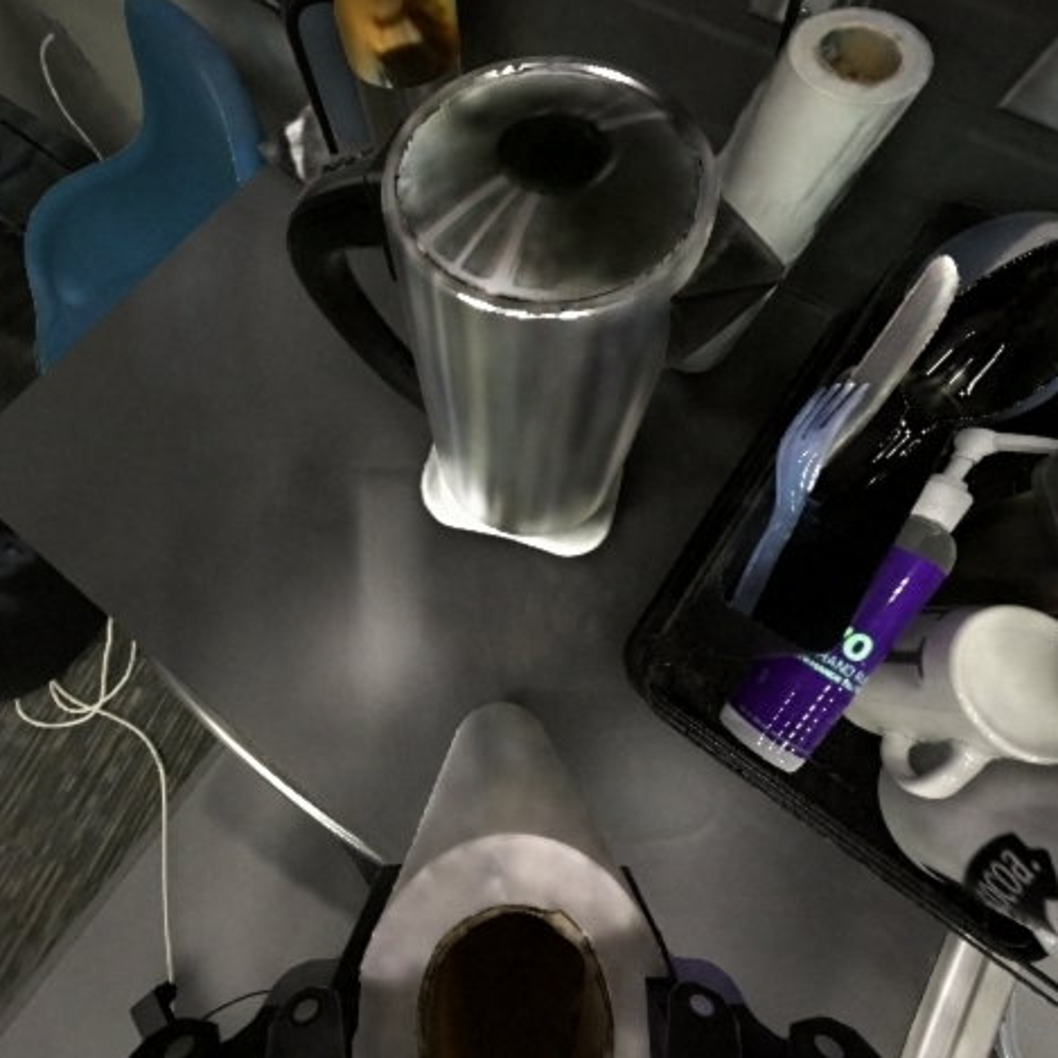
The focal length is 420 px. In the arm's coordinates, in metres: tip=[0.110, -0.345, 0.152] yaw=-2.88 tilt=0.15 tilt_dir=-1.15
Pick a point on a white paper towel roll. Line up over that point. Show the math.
White paper towel roll: at (822, 140)
Spot straight below the gripper: (513, 736)
Offset right in the image ≈ 0.161 m
Offset up in the image ≈ 0.318 m
Image right, in the arm's axes = (cos(yaw), sin(yaw)) = (cos(-2.88), sin(-2.88)) = (-0.966, -0.259)
Image up, in the arm's axes = (-sin(yaw), cos(yaw)) = (0.259, -0.966)
Move = offset right × image right + offset up × image up = 0.161 × (-0.966, -0.259) + 0.318 × (0.259, -0.966) = (-0.073, -0.349) m
Goal = tip + move = (0.110, -0.345) + (-0.073, -0.349) = (0.037, -0.694) m
Distance to move = √((-0.073)² + (-0.349)²) = 0.357 m
Lined up already (within 0.02 m)? 0.357 ≥ 0.02, so no
